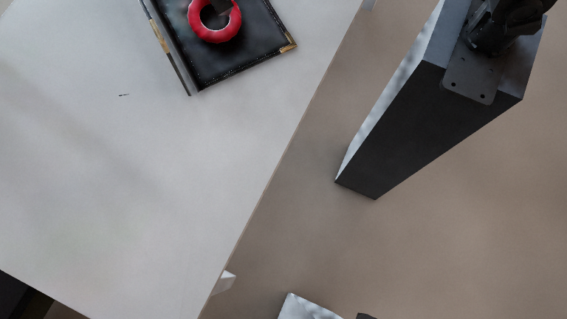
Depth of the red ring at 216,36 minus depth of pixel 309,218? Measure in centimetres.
-70 centimetres

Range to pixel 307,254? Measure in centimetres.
123 centimetres

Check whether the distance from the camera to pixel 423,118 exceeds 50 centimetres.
yep

